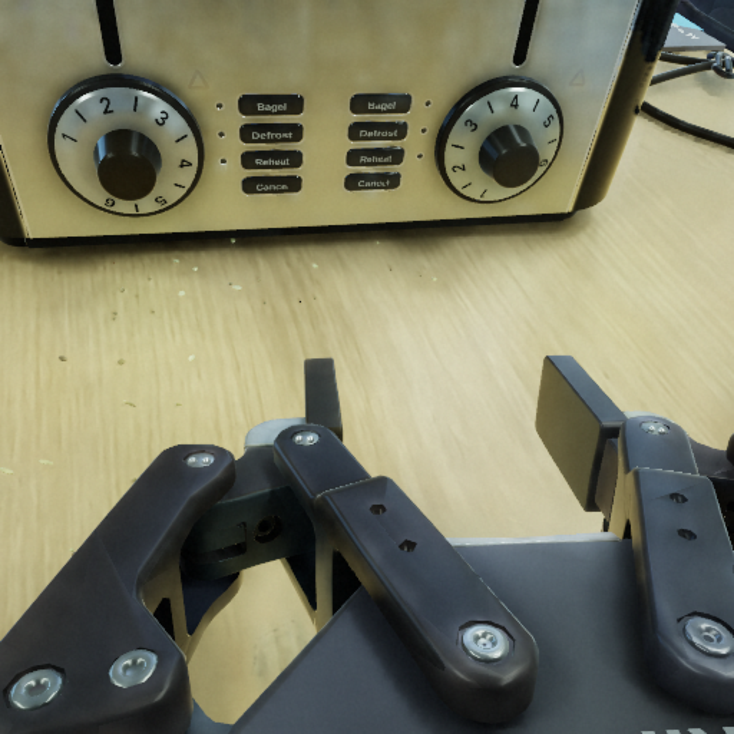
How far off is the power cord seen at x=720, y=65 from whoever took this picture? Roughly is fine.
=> 46 centimeters.
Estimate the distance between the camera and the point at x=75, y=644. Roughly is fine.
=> 8 centimeters.
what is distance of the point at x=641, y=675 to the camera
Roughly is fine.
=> 8 centimeters.
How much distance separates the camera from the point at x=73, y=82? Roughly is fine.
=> 22 centimeters.
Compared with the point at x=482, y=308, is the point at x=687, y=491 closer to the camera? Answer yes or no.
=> Yes.
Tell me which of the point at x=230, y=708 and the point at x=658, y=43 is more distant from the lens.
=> The point at x=658, y=43.
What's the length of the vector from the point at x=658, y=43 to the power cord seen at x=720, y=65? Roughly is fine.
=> 24 centimeters.
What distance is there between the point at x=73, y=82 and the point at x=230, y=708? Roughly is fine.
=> 19 centimeters.
